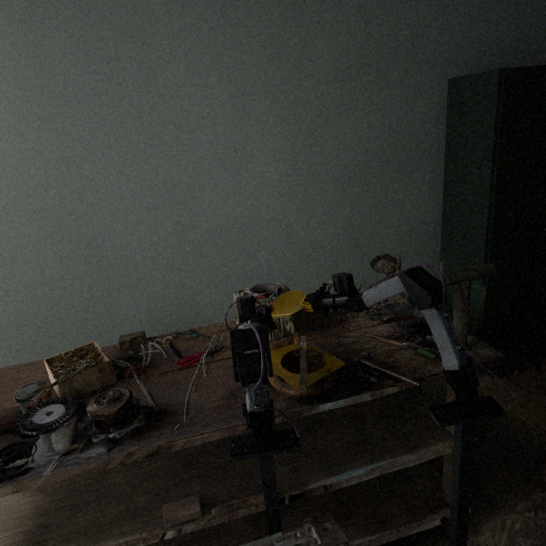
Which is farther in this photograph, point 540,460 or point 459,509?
point 540,460

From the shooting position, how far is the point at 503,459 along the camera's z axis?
2295mm

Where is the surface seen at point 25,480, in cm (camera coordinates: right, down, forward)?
(-71.0, 59.5, 118.5)

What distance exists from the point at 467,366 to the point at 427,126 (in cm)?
207.1

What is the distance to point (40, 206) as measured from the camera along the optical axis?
7.583 ft

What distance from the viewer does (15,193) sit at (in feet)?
7.41

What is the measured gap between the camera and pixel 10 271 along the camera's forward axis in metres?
2.37

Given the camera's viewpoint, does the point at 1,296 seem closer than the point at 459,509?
No

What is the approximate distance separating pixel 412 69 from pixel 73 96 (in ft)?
6.66

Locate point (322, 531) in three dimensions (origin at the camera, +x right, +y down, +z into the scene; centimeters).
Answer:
(14.1, 73.3, 117.2)

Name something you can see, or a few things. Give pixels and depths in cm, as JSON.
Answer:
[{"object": "round wheel", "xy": [60, 425], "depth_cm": 122.5}, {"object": "yellow sheet", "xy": [287, 374], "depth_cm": 136.3}, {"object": "round metal machine component", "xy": [113, 408], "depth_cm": 127.2}]

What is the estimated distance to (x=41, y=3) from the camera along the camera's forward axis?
2045 mm

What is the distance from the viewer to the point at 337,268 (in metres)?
2.92

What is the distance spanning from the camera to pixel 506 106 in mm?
2385

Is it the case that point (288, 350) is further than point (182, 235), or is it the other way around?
point (182, 235)

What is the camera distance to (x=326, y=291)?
1.53 metres

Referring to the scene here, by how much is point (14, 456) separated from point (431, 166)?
9.215 feet

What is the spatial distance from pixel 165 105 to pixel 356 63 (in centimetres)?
118.1
